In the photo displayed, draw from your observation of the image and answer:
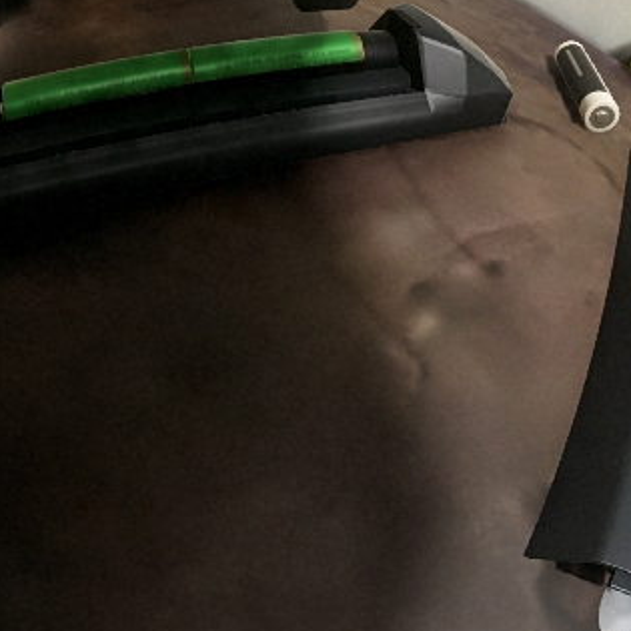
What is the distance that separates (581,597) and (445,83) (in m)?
0.131

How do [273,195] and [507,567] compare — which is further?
[273,195]

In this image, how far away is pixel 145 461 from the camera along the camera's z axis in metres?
0.087

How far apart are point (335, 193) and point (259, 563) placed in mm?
88

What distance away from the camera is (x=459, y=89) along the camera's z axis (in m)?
0.133

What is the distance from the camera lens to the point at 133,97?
0.363 ft

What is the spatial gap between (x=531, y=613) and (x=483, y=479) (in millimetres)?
28

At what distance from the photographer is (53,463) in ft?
0.274

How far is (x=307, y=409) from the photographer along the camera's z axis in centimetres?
9.6

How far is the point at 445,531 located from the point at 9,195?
113 mm

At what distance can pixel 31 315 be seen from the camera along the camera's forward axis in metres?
0.099

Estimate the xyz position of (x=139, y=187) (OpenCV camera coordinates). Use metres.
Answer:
(-0.042, -0.029, 0.115)

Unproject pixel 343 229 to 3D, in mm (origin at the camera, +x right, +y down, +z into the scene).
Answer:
(7, -20, 122)

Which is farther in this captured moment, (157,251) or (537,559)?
(157,251)

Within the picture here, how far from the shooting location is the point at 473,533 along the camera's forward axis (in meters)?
0.086

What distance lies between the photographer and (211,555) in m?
0.080

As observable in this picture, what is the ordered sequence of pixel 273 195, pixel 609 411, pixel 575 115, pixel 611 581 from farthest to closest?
1. pixel 575 115
2. pixel 273 195
3. pixel 609 411
4. pixel 611 581
